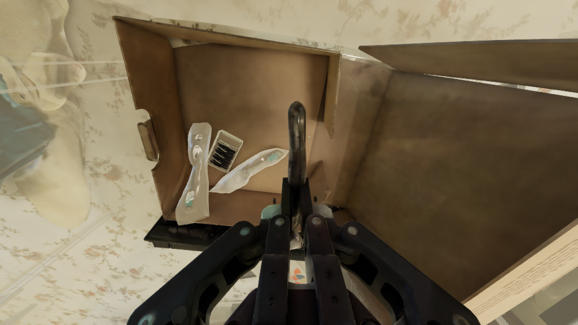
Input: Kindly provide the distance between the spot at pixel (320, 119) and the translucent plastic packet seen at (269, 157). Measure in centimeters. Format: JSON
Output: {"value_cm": 12}
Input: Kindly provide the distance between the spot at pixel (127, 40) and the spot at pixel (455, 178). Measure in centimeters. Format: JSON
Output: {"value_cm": 41}
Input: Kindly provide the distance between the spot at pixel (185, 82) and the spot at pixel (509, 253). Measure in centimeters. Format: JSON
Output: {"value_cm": 47}
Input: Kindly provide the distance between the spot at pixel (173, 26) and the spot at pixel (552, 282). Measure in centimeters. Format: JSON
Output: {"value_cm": 43}
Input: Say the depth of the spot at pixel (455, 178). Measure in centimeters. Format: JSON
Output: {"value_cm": 22}
